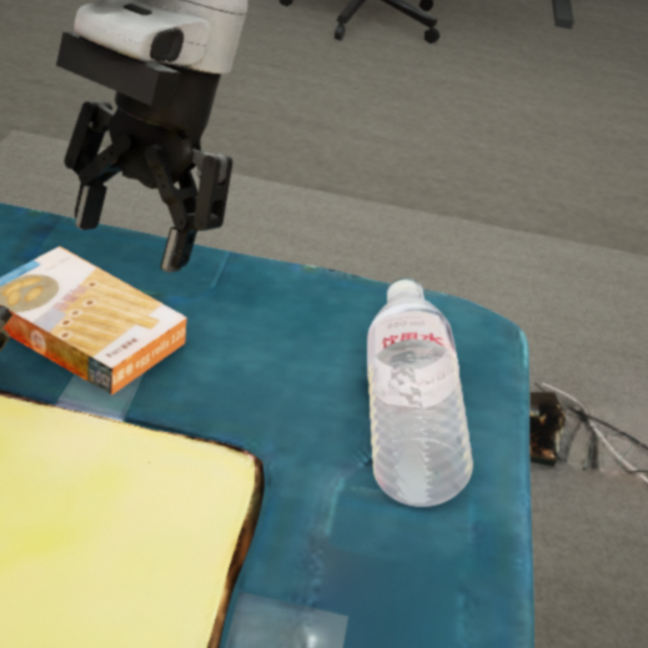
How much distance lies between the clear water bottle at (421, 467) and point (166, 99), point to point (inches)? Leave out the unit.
12.4
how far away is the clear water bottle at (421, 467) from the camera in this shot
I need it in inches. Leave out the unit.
26.4
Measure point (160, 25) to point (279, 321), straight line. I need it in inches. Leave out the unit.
11.4
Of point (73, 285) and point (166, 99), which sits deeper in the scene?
point (73, 285)
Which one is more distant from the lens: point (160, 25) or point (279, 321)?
point (279, 321)
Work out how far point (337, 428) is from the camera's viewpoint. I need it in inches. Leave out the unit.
29.9
